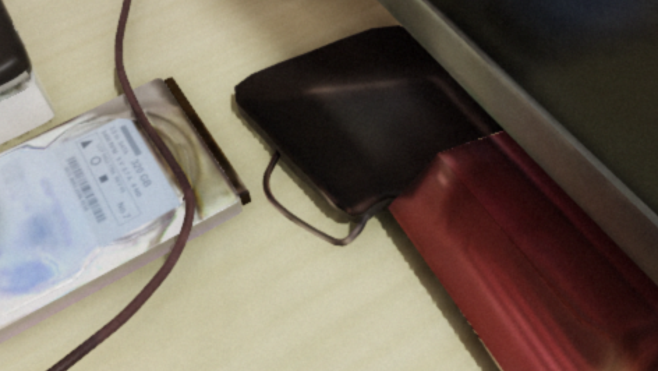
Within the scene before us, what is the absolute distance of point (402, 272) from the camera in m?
0.230

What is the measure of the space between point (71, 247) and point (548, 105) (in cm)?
16.6

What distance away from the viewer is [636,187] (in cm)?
16.6

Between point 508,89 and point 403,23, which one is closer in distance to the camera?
point 508,89

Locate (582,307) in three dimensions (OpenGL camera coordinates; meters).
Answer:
(0.073, -0.035, -0.188)

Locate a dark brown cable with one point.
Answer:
(67, 361)

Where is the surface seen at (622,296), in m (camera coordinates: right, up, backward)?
(0.086, -0.032, -0.189)

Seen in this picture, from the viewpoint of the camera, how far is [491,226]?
20.6 centimetres

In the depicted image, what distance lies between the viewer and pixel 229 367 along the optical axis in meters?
0.213

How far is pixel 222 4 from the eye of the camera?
12.15 inches

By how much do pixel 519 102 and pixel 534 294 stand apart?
5.8cm

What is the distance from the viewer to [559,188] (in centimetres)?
21.0

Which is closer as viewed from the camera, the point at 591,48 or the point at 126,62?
the point at 591,48

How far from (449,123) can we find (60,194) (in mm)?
149

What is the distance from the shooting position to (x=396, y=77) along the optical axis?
26.1 centimetres

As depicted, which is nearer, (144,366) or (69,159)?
(144,366)

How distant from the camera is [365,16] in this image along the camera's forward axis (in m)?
0.302

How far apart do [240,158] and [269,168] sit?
0.015 metres
